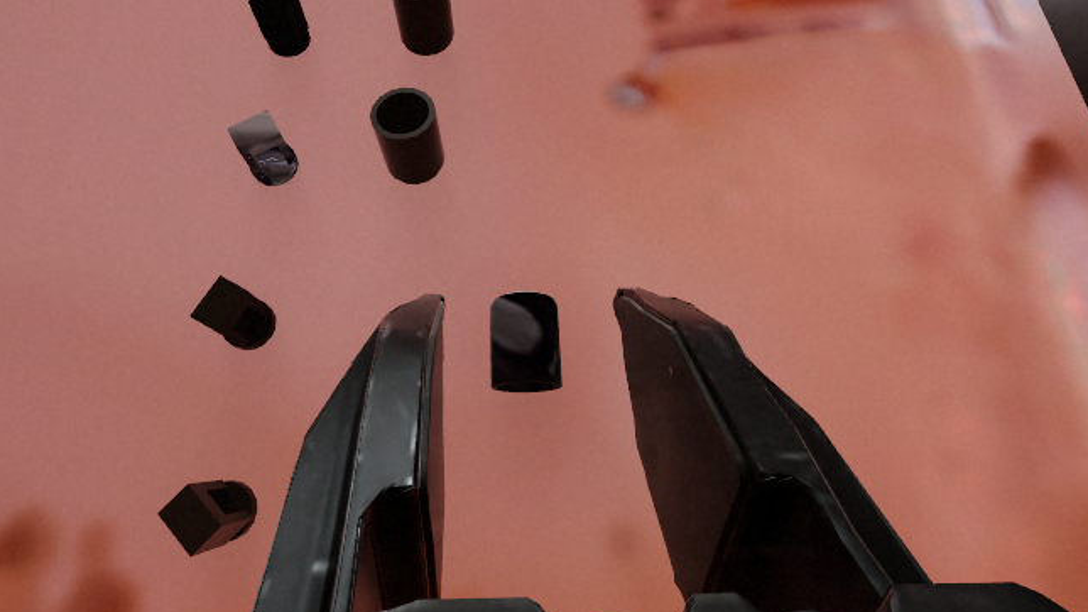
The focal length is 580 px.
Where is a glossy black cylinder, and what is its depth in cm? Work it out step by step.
Pixel: (519, 371)
Edge pixels: (490, 341), (558, 341)
Size in pixels = 558 - 490 = 68 px
Actual size ~ 1.4 cm
Distance from the camera = focal length * actual size / size in pixels = 580 * 1.4 / 68 = 11.9 cm
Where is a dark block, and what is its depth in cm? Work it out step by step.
Pixel: (232, 311)
Edge pixels: (223, 337), (252, 294)
Size in pixels = sqrt((252 - 223)**2 + (337 - 294)**2) = 52 px
Actual size ~ 1.0 cm
Distance from the camera = focal length * actual size / size in pixels = 580 * 1.0 / 52 = 11.2 cm
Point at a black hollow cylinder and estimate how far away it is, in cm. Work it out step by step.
Pixel: (435, 34)
Edge pixels: (395, 11), (450, 3)
Size in pixels = sqrt((450 - 395)**2 + (11 - 3)**2) = 56 px
Actual size ~ 1.4 cm
Distance from the camera = focal length * actual size / size in pixels = 580 * 1.4 / 56 = 14.5 cm
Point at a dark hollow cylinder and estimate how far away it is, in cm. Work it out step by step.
Pixel: (402, 137)
Edge pixels: (397, 89), (420, 184)
Size in pixels = sqrt((420 - 397)**2 + (184 - 89)**2) = 98 px
Actual size ~ 2.2 cm
Distance from the camera = focal length * actual size / size in pixels = 580 * 2.2 / 98 = 13.0 cm
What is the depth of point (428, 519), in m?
0.059
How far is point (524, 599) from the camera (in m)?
0.030
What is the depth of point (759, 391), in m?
0.066
